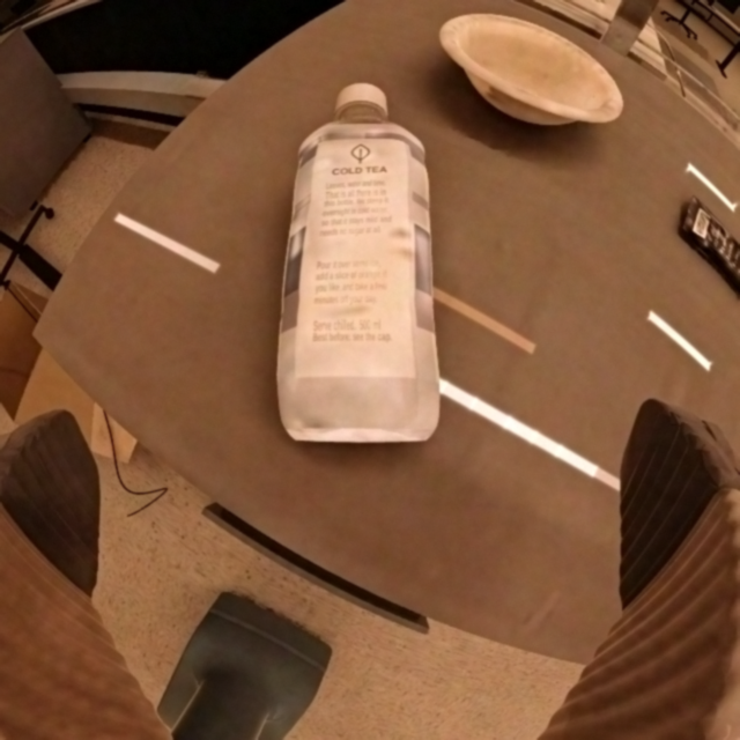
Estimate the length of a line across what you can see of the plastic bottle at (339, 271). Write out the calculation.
Physical size ≈ 5.7 cm
Endpoints: (284, 271), (432, 271)
Size in the image = 432 − 284 = 148 px
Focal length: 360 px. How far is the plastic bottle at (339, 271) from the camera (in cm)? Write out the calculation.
Depth = focal length × physical size ÷ size in the image = 360 × 5.7 ÷ 148 = 13.9 cm
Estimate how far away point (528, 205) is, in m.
0.201
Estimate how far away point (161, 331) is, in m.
0.184
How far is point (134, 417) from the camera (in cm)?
17.5
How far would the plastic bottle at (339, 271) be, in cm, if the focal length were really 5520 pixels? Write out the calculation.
Depth = focal length × physical size ÷ size in the image = 5520 × 5.7 ÷ 148 = 212.6 cm
